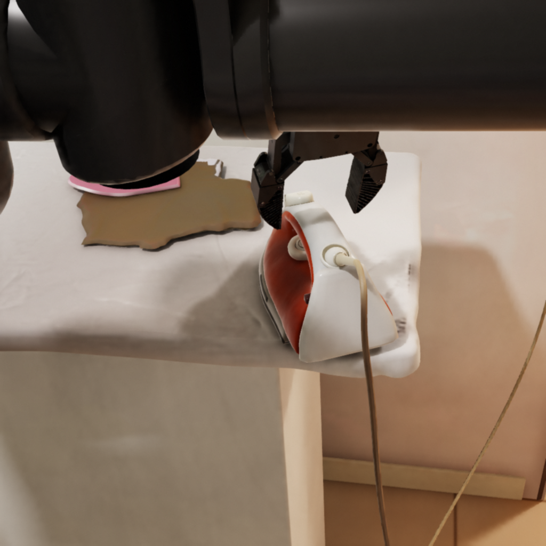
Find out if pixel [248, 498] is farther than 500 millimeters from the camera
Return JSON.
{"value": true}

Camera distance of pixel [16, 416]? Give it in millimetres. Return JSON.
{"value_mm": 1123}

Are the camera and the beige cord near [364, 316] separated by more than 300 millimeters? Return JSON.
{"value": true}

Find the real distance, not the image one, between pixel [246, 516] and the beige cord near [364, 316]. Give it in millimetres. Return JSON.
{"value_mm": 577}

